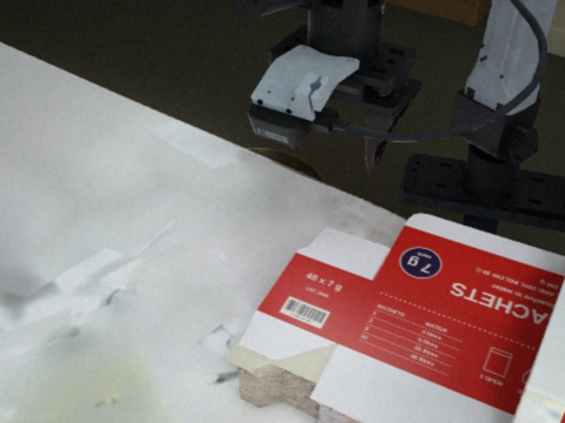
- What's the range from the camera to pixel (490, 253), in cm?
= 73.7
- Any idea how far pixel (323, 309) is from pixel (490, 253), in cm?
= 18.8
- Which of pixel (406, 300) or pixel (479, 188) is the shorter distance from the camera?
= pixel (406, 300)
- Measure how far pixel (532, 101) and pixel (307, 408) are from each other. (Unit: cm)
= 40.0
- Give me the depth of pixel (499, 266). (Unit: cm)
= 72.4
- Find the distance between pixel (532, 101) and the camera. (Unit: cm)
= 76.3
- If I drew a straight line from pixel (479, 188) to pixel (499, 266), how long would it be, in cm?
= 15.5
